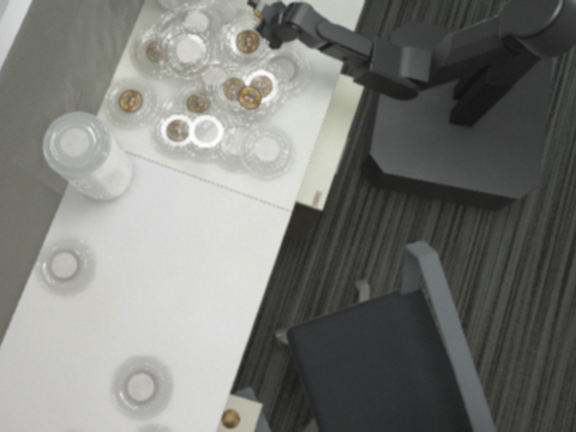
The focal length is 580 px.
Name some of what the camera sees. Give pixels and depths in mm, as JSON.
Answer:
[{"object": "clear lid", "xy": [189, 112], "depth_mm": 1515}, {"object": "office chair", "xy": [340, 354], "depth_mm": 1751}]

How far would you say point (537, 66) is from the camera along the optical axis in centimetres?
219.0

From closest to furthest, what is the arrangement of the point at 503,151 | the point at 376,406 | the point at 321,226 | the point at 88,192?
the point at 88,192
the point at 376,406
the point at 503,151
the point at 321,226

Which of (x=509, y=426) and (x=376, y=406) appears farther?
(x=509, y=426)

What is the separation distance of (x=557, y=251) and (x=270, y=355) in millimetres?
1177

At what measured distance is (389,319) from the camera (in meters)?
1.78

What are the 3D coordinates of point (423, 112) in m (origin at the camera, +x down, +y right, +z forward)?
(-0.377, 0.488, 2.133)

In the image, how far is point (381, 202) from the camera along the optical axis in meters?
2.30

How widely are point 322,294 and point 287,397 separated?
1.320 feet

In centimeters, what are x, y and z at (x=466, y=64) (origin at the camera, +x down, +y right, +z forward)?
(-34.7, 40.6, 134.9)

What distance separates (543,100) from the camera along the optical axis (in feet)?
7.10

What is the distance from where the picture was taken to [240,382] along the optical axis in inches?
84.34

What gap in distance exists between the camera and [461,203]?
7.446 feet

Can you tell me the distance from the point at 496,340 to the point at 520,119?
0.82 meters

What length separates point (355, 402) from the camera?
5.663 ft

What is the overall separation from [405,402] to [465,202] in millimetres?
856

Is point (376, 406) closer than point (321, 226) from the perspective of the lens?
Yes

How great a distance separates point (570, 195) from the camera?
7.706 ft
